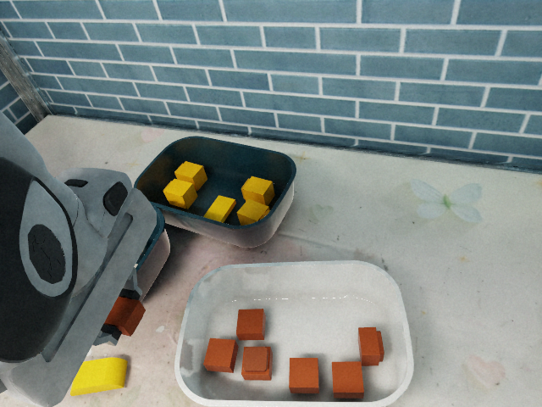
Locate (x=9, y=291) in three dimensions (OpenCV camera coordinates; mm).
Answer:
(-116, 39, 174)

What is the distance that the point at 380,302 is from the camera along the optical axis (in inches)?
19.03

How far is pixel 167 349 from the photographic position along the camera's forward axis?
0.496 meters

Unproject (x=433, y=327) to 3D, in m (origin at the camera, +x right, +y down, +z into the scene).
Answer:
(0.192, 0.147, 0.467)

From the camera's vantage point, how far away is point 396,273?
0.522 metres

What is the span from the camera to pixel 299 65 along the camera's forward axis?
0.646 m

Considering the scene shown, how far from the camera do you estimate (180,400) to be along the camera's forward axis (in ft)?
1.482

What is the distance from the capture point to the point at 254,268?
0.482 m

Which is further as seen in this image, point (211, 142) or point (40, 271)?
point (211, 142)

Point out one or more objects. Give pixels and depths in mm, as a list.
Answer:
- yellow arched toy brick (103,370): 465 mm
- reddish brown toy brick (368,338): 434 mm

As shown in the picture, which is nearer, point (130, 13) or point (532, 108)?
point (532, 108)

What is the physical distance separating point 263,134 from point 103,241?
508 millimetres

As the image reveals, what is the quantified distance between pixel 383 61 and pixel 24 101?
837 mm

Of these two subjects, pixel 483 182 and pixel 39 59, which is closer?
pixel 483 182

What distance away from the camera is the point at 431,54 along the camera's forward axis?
559 mm

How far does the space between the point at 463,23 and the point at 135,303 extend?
532mm

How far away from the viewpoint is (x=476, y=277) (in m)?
0.502

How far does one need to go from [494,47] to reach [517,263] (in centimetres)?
28.5
